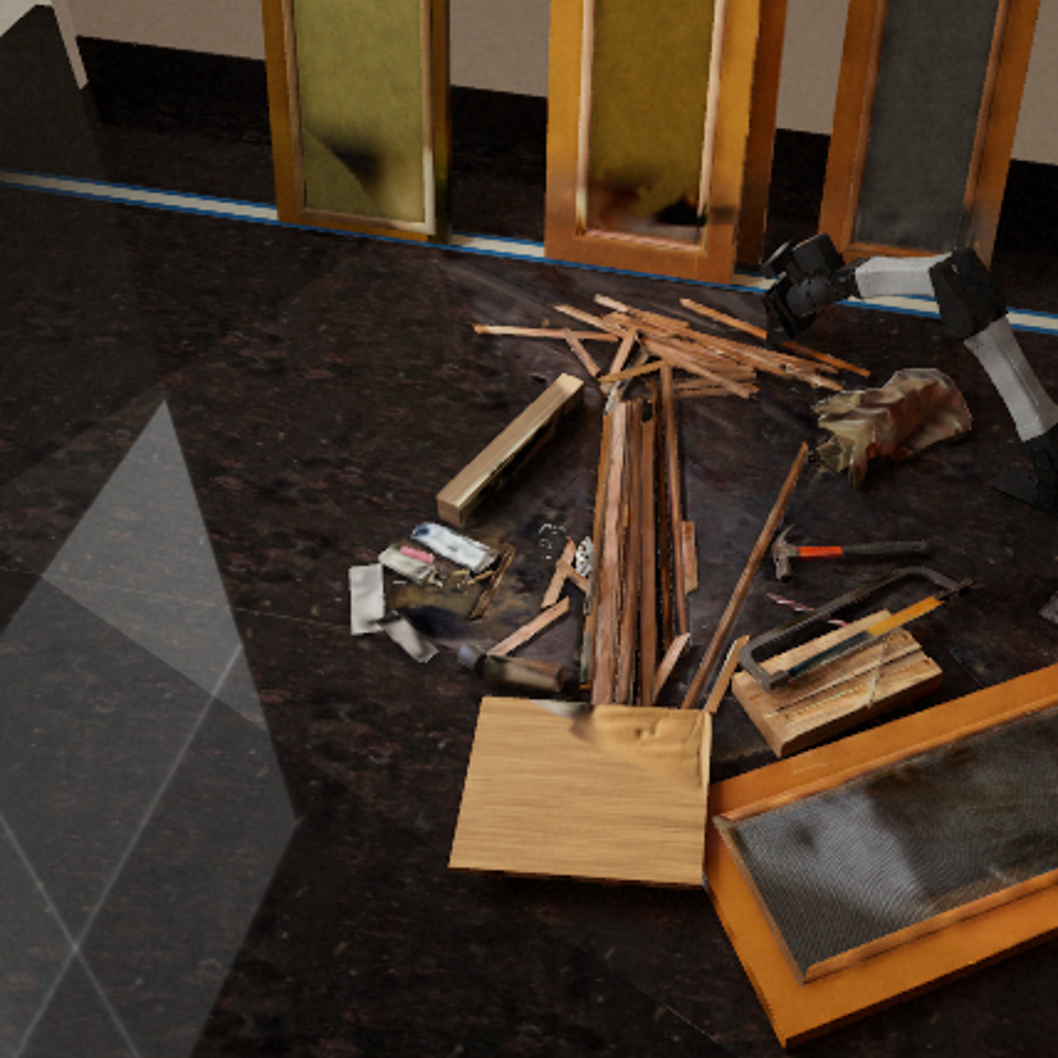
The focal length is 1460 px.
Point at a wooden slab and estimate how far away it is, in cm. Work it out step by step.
Position in the image: (525, 762)
Opposite edges: (465, 786), (706, 802)
Size in pixels = sqrt((706 - 465)^2 + (802 - 786)^2) = 242 px
Real size ≈ 32.9 cm
Distance = focal length * real size / size in pixels = 1460 * 32.9 / 242 = 198.5 cm
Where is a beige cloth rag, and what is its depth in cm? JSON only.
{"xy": [928, 416], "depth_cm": 257.3}
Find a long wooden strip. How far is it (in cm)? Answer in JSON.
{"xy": [606, 621], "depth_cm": 223.0}
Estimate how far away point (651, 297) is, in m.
2.839
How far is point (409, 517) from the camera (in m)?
2.415
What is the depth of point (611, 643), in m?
2.200
